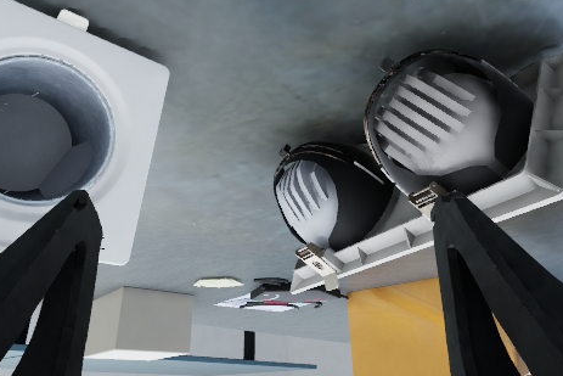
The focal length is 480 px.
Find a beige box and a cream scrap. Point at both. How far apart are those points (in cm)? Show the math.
Beige box: at (124, 327), depth ≈ 93.3 cm
Cream scrap: at (209, 284), depth ≈ 92.4 cm
Offset across the image ≈ 18.9 cm
Depth offset = 93.3 - 92.4 = 0.9 cm
Straight-line distance = √(offset across the image² + depth offset²) = √(18.9² + 0.9²) = 18.9 cm
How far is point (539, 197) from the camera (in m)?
0.245
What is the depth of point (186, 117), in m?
0.403
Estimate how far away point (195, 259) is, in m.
0.801
